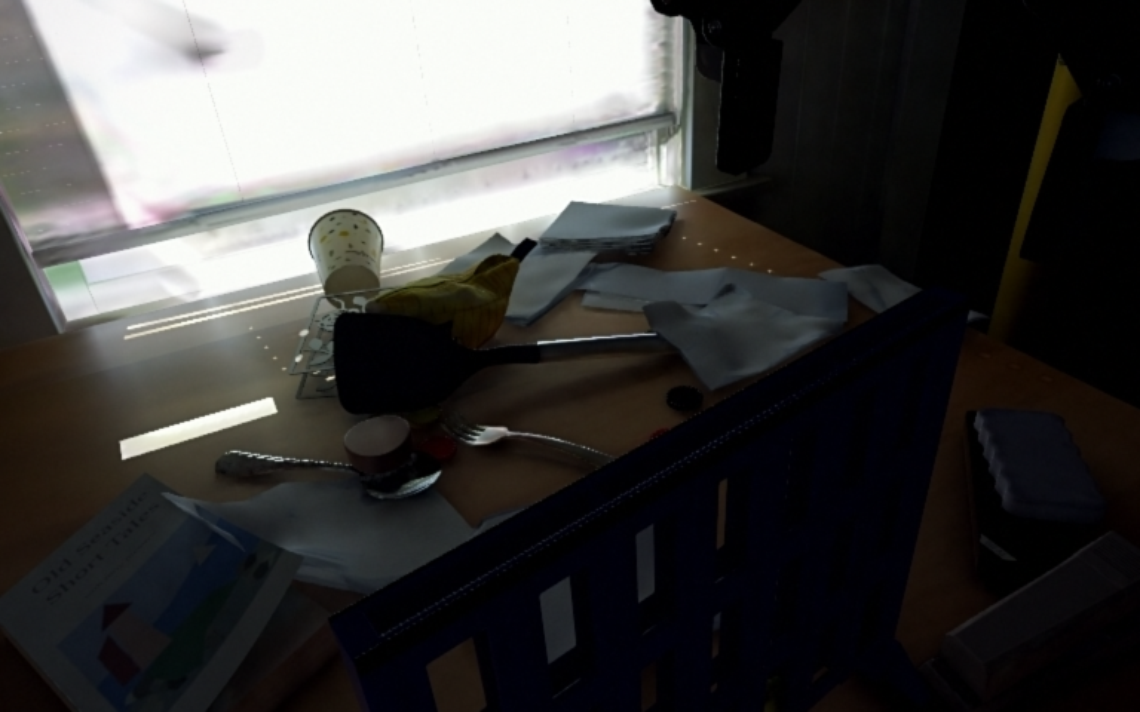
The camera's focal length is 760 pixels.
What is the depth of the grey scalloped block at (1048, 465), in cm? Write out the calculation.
True span ≈ 6.5 cm
Opposite edges: (994, 486), (1080, 453)
Apparent span = √((1080 − 994)² + (486 − 453)²) = 92 px
Distance = focal length × true span / apparent span = 760 × 6.5 / 92 = 53.7 cm
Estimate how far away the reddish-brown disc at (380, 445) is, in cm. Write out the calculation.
True span ≈ 5.2 cm
Opposite edges: (346, 454), (412, 437)
Apparent span = √((412 − 346)² + (454 − 437)²) = 68 px
Distance = focal length × true span / apparent span = 760 × 5.2 / 68 = 58.1 cm
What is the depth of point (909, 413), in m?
0.33
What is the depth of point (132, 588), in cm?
47.6
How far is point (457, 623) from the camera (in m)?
0.19
